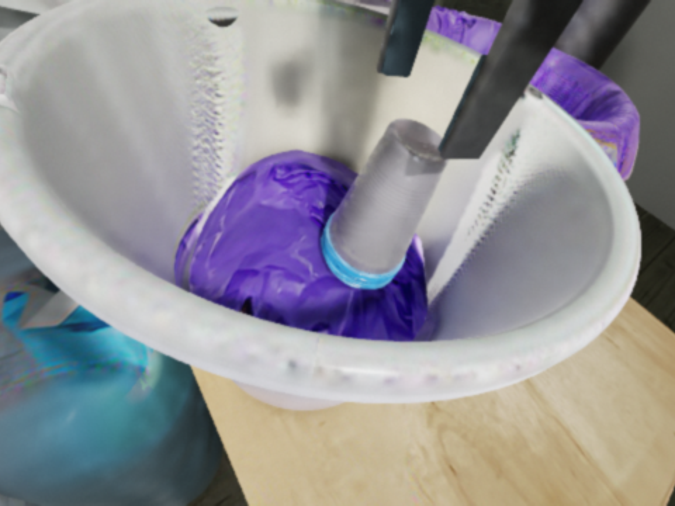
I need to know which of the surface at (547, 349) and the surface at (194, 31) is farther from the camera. the surface at (194, 31)
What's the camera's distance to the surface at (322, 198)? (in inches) about 11.9 in
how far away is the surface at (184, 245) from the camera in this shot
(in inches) about 11.2 in
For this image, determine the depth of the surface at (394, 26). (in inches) about 7.2 in
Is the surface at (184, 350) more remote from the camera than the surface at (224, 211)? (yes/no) no
